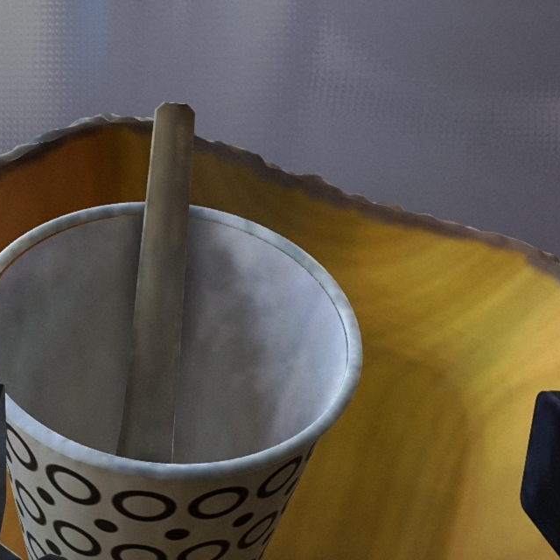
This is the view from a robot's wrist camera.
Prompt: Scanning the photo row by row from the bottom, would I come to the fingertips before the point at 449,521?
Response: no

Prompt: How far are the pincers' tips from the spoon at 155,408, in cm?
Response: 8.8 centimeters

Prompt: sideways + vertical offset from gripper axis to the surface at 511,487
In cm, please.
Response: right by 10.3 centimeters, then down by 8.6 centimeters

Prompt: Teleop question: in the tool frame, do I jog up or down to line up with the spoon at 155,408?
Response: down

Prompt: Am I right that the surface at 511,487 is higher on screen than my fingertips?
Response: no

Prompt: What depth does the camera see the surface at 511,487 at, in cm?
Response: 31.7 centimeters

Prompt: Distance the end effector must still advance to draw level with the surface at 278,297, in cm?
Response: 8.2 centimeters

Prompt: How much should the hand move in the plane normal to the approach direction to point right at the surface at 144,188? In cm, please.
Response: left by 0.9 centimeters, then down by 1.5 centimeters

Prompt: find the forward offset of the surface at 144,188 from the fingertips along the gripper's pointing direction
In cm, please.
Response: 25.0 centimeters

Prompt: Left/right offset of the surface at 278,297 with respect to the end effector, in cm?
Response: right by 1.8 centimeters

